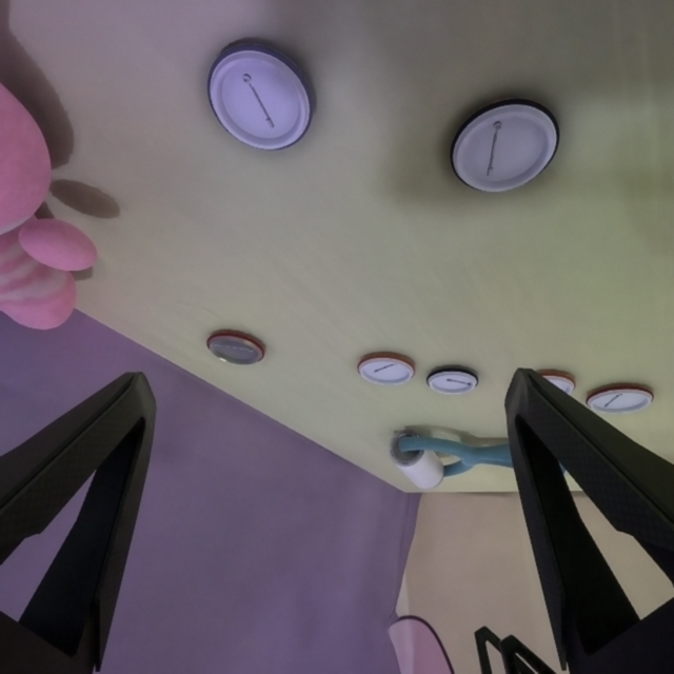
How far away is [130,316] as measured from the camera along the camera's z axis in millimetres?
360

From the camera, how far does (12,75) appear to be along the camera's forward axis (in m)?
0.19

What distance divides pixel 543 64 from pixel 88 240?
22.9 centimetres

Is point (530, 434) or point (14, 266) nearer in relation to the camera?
point (530, 434)

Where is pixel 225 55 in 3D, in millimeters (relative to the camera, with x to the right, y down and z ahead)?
(-43, -108, 166)

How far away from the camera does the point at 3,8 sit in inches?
6.56

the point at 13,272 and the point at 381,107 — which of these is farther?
the point at 13,272

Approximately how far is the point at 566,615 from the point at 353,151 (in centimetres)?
18.8

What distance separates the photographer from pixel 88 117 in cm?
20.3

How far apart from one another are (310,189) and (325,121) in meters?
0.04

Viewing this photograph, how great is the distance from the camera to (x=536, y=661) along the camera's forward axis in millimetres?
356

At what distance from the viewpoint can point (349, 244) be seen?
0.26 metres

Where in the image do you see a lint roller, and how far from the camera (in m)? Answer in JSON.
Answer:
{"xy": [420, 469], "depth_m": 0.505}

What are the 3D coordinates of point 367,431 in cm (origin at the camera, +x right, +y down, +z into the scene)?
(3.7, 11.7, 53.7)

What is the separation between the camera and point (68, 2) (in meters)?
0.16

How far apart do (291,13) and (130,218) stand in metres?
0.15

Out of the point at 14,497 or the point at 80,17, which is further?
the point at 80,17

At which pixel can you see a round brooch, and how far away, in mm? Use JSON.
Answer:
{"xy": [497, 142], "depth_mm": 185}

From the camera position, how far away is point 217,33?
0.17 meters
